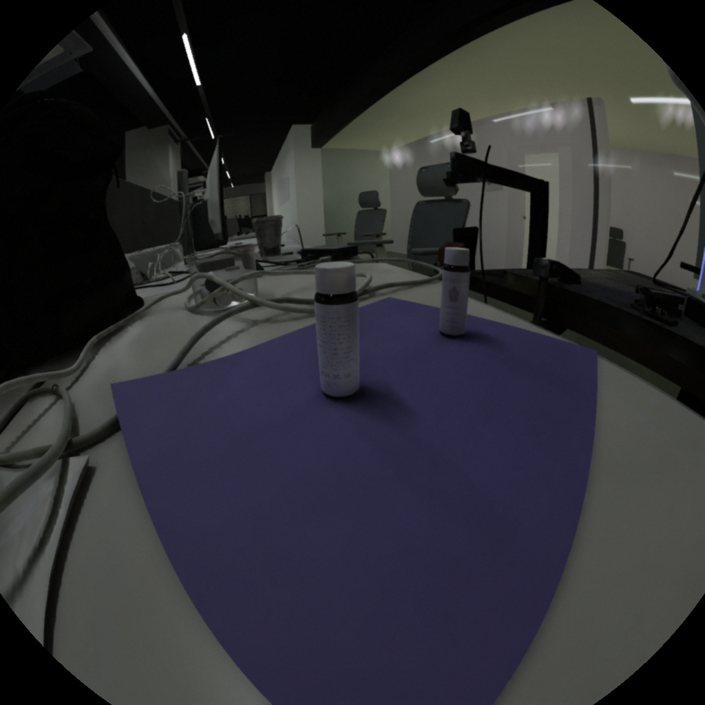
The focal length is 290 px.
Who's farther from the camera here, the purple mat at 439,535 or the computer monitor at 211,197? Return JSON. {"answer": "computer monitor"}
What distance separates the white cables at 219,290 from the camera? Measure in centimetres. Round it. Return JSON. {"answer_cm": 34}
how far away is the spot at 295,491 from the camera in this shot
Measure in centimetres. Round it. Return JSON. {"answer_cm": 11}
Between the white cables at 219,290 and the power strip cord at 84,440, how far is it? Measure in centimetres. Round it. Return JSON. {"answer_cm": 26}
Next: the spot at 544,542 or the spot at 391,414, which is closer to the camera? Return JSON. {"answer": "spot at 544,542"}
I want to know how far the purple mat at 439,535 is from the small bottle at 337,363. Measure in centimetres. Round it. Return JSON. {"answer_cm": 10}
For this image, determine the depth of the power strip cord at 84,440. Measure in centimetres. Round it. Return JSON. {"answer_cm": 12}
